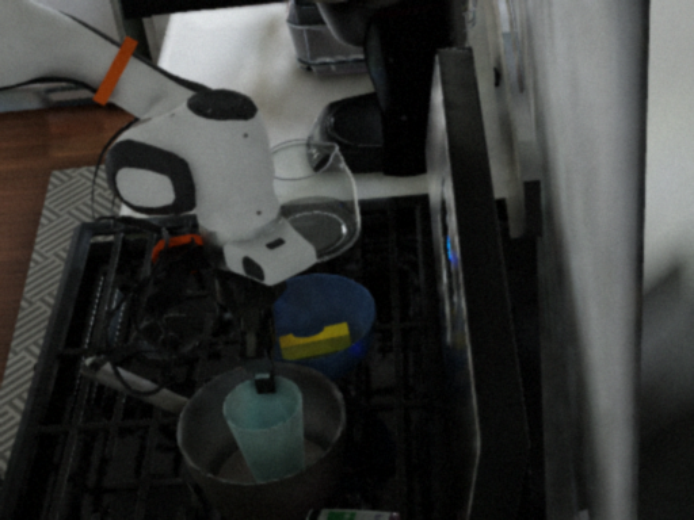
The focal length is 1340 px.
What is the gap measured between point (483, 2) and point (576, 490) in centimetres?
116.5

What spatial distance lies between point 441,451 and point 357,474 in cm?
12.3

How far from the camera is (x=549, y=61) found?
4.992 ft

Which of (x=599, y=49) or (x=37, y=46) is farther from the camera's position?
(x=37, y=46)

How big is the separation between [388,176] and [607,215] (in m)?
1.070

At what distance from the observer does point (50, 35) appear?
1.415 meters

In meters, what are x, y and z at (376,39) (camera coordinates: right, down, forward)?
(0.042, -0.321, 1.951)

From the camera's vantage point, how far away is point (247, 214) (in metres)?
1.374

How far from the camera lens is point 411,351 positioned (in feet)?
5.953

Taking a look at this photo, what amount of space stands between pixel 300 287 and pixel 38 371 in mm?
365

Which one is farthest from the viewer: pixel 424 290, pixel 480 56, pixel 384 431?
pixel 480 56

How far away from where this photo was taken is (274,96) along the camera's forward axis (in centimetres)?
233.0

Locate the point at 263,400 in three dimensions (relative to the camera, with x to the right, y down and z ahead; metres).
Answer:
(-0.096, 0.161, 1.536)

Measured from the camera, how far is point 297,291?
1766 millimetres

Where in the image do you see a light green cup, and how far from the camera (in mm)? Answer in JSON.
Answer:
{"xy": [256, 417], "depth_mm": 1544}

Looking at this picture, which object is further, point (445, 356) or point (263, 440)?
point (445, 356)

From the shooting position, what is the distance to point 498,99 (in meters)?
2.237

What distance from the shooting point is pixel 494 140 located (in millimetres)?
2143
